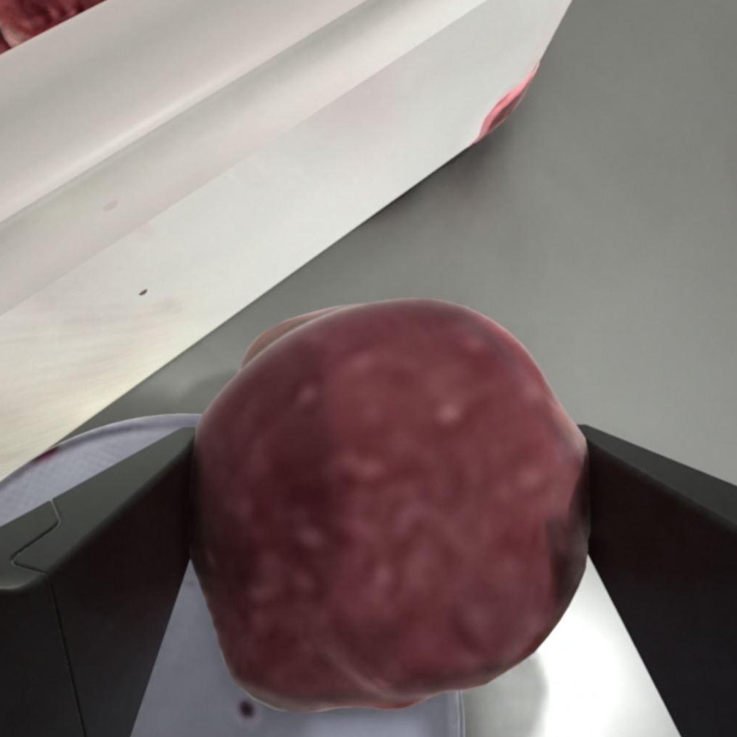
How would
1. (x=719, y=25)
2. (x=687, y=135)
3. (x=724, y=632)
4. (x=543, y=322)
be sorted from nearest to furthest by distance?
1. (x=724, y=632)
2. (x=543, y=322)
3. (x=687, y=135)
4. (x=719, y=25)

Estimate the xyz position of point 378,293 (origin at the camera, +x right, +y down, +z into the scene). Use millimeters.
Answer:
(4, -28, 218)

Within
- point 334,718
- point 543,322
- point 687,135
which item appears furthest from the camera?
point 687,135

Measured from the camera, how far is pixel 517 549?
83mm

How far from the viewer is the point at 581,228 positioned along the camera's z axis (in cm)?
23.2

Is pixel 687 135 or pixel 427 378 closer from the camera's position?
pixel 427 378

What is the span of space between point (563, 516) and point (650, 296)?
0.157 metres

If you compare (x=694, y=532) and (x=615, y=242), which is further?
(x=615, y=242)

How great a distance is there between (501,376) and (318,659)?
52 millimetres

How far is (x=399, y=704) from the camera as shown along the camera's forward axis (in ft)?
0.306

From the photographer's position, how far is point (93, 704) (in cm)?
6.7

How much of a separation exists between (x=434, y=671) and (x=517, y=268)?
16.8 cm

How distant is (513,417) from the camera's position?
0.292 feet

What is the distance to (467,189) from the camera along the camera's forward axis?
23.6cm

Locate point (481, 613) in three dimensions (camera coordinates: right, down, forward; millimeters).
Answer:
(15, 33, 82)

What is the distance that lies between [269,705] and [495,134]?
22.5 cm

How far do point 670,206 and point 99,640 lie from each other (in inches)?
9.73

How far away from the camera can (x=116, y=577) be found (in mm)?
71

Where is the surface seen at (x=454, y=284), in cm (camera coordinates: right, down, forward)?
(3.2, -3.2, 22.1)

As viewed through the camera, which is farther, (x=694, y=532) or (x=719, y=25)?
(x=719, y=25)

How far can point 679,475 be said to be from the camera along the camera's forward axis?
86 millimetres

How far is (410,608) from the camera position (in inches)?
3.21

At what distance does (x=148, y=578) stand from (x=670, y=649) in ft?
0.237
